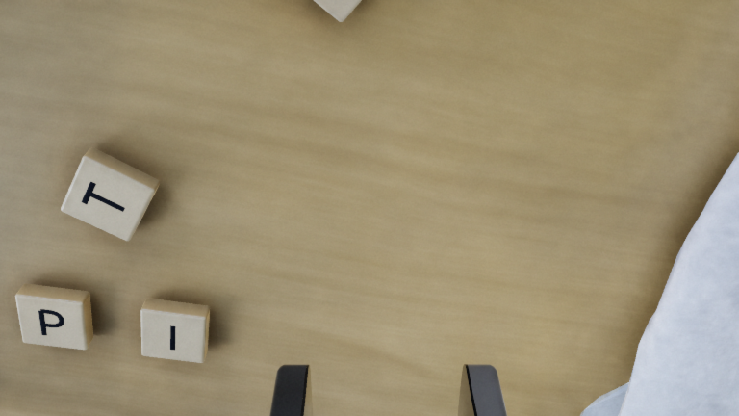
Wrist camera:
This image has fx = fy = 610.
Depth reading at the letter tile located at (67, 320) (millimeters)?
178 mm
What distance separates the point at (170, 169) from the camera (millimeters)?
160 mm
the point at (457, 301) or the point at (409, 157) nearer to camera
the point at (409, 157)
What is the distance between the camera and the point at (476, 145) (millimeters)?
157 mm
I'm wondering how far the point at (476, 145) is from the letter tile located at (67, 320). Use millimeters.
128 mm
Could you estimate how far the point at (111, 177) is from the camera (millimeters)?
154 mm
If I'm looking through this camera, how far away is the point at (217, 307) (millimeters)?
185 mm
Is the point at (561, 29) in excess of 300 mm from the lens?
no
